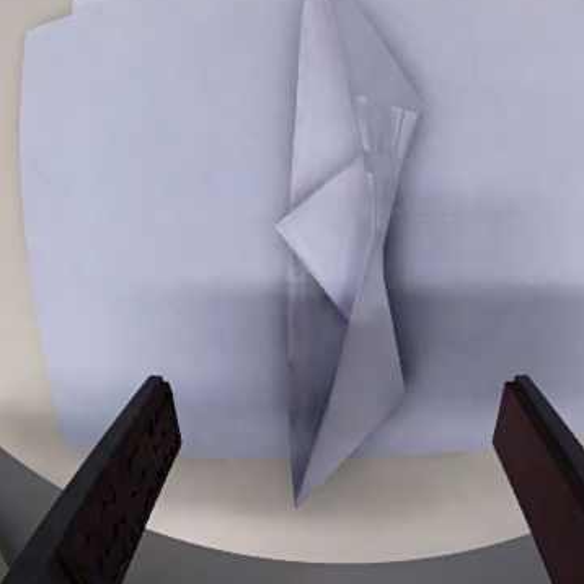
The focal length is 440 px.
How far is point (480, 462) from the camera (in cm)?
18.6
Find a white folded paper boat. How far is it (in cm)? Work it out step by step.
Location: (341, 172)
Edge pixels: (276, 227), (386, 234)
Size in pixels = √((386 - 276)² + (234 - 227)²) = 110 px
Real size ≈ 3.9 cm
Depth = focal length · real size / size in pixels = 440 · 3.9 / 110 = 15.6 cm
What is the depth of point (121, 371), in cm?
17.5
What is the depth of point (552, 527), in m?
0.067
